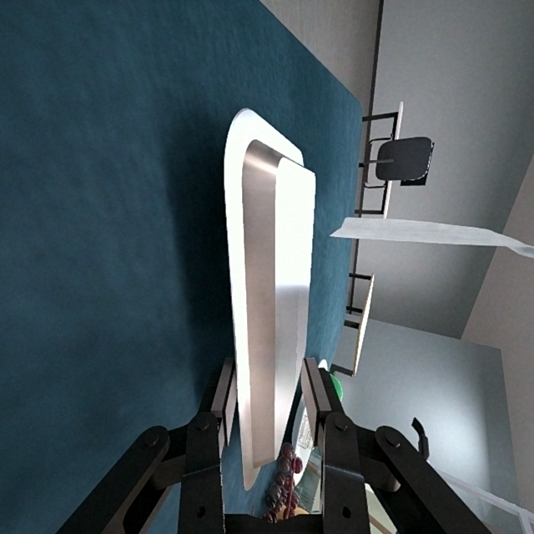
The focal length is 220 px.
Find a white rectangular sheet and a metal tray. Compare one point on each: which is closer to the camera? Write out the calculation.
White rectangular sheet: pixel (450, 231), depth: about 24.2 cm
Metal tray: pixel (256, 173), depth: about 10.4 cm
Compare the depths: 10.4 < 24.2
Answer: metal tray
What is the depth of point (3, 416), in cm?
6.9
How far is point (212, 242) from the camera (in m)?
0.140
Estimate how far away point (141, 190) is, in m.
0.096
